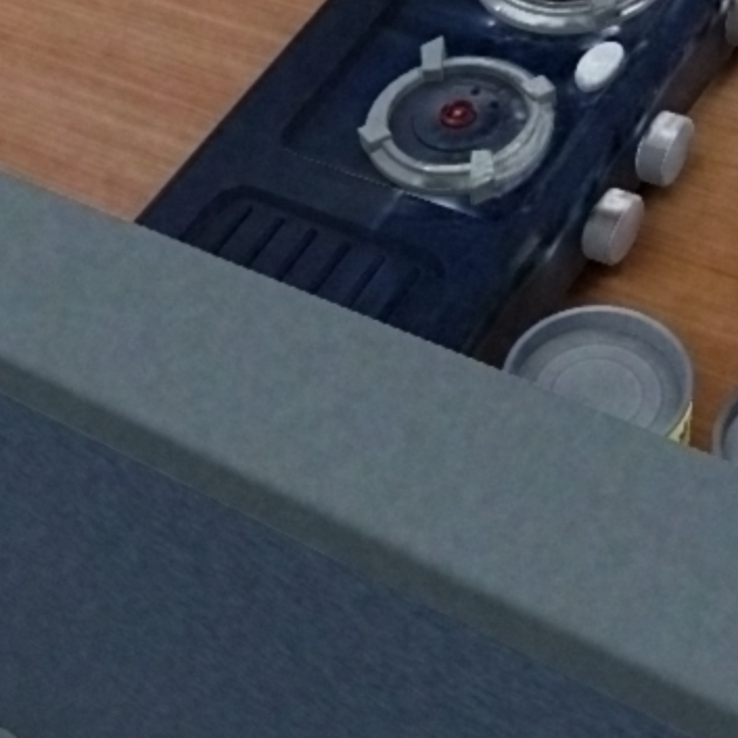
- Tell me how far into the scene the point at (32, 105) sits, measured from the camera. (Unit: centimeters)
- Around 67.8 centimeters
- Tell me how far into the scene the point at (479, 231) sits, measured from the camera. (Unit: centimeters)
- Around 52.2 centimeters
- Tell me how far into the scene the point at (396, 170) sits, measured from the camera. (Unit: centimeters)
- Around 54.7 centimeters
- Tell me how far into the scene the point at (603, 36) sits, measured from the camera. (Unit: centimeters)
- Around 58.0 centimeters
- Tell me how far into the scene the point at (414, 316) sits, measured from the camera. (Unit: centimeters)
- Around 50.7 centimeters
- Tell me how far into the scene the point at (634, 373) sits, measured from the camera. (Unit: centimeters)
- Around 47.3 centimeters
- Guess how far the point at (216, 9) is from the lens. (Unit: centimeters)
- Around 69.9 centimeters
